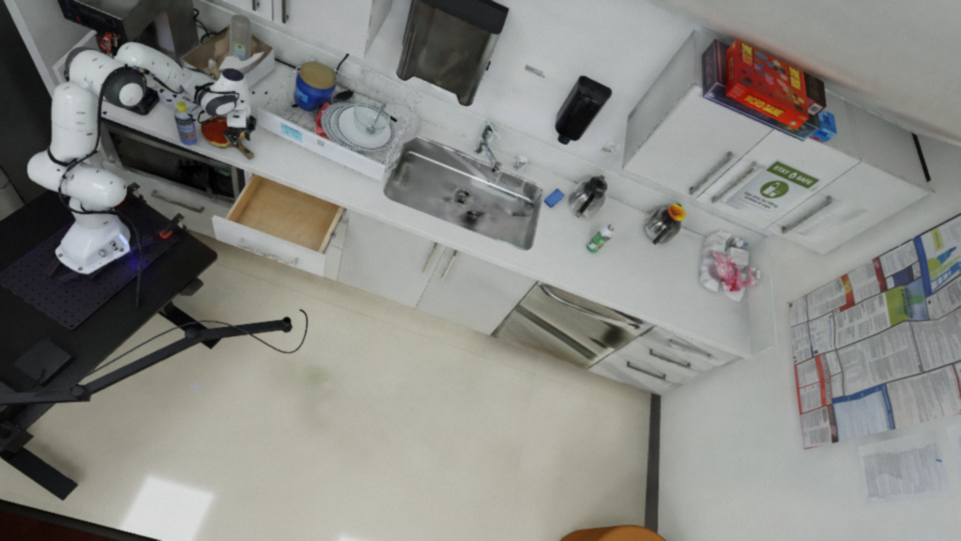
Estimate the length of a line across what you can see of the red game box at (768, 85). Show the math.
True span ≈ 28.1 cm
Opposite edges: (726, 64), (806, 104)
Apparent span = √((806 − 726)² + (104 − 64)²) = 89 px
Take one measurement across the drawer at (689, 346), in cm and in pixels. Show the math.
True span ≈ 45.6 cm
Opposite edges: (646, 330), (729, 361)
Apparent span = √((729 − 646)² + (361 − 330)²) = 89 px
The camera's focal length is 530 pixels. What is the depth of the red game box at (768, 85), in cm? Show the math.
Depth = focal length × true span / apparent span = 530 × 28.1 / 89 = 167.3 cm
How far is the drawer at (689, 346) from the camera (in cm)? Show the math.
Depth = focal length × true span / apparent span = 530 × 45.6 / 89 = 271.6 cm
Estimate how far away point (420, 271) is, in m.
2.623
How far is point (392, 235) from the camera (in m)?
2.411
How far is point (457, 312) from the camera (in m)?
2.877
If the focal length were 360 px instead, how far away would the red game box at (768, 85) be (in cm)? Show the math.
Depth = focal length × true span / apparent span = 360 × 28.1 / 89 = 113.7 cm
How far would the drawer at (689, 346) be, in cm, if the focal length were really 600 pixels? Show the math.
Depth = focal length × true span / apparent span = 600 × 45.6 / 89 = 307.4 cm
